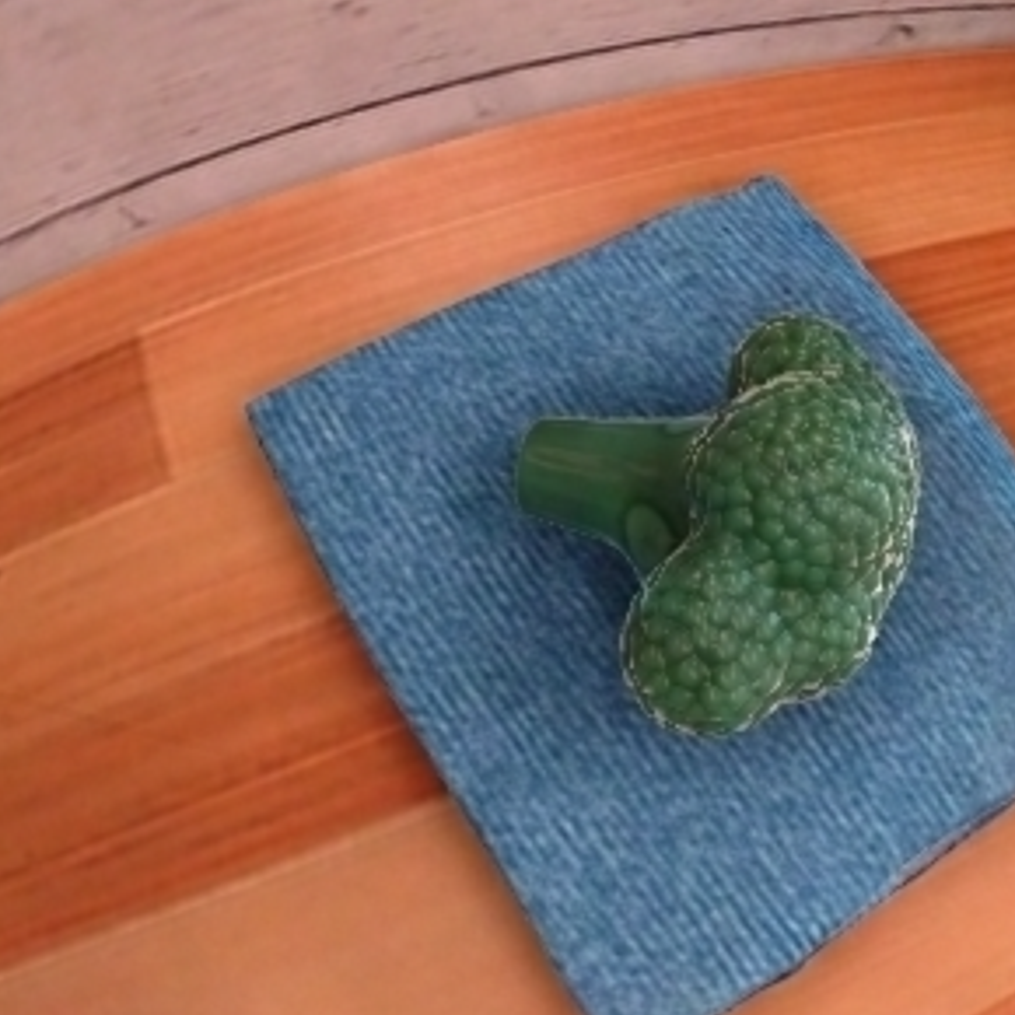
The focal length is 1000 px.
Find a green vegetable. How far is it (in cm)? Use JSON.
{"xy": [817, 519], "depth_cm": 10.6}
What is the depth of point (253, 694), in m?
0.132
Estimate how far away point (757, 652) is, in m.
0.109
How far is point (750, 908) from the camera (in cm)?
12.9
